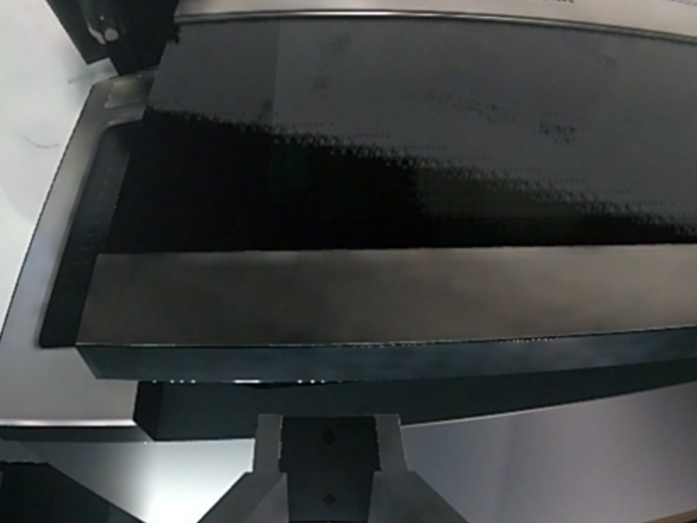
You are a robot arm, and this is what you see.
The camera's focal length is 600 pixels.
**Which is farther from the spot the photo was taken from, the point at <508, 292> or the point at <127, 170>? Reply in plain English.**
the point at <127, 170>

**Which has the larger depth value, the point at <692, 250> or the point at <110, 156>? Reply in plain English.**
The point at <110, 156> is more distant.

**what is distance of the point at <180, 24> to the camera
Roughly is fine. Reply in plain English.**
36 cm, roughly.

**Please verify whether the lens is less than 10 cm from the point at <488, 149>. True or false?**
False

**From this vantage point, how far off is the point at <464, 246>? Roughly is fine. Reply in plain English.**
It's about 25 cm away.

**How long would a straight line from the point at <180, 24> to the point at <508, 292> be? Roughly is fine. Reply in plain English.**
It comes to 27 cm.

